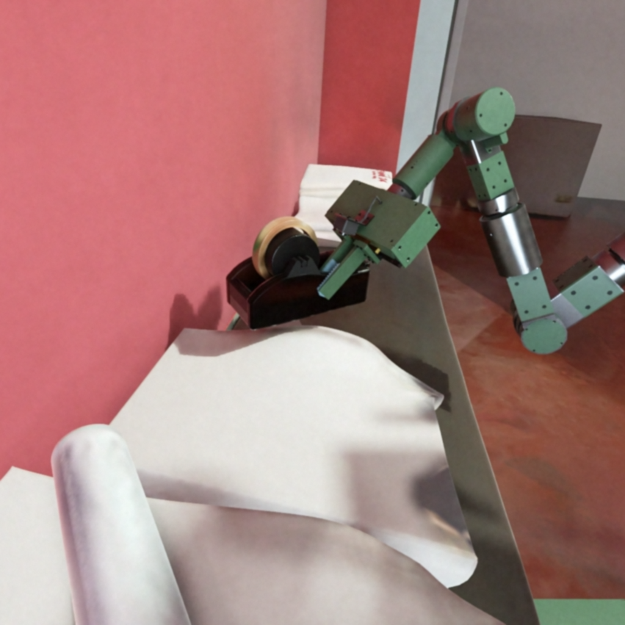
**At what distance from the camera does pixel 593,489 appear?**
127.1 centimeters

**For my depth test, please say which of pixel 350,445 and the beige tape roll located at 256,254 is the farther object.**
the beige tape roll located at 256,254

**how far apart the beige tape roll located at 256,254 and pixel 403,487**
32.7 centimeters

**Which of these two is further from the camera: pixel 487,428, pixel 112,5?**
pixel 487,428

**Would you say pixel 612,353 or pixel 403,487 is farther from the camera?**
pixel 612,353

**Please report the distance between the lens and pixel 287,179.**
134.5 centimeters

